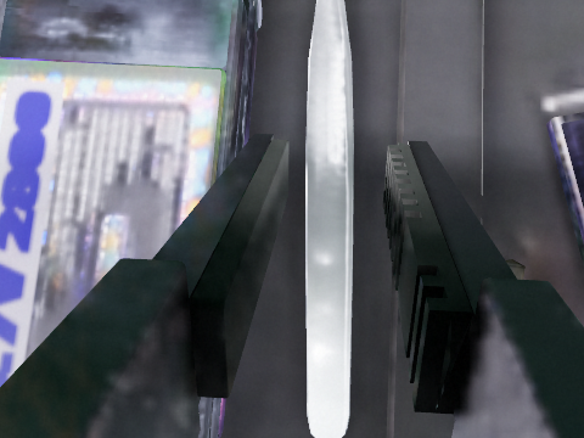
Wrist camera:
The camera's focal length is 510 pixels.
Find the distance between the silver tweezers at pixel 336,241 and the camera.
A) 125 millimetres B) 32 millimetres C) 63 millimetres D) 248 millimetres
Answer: A
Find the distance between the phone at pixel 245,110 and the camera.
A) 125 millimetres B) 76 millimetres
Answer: A
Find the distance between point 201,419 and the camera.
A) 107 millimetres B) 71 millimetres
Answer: A
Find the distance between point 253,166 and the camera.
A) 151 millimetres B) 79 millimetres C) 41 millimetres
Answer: B
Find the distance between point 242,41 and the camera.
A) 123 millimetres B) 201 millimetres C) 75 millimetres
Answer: A
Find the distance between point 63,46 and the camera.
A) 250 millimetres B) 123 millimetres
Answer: B
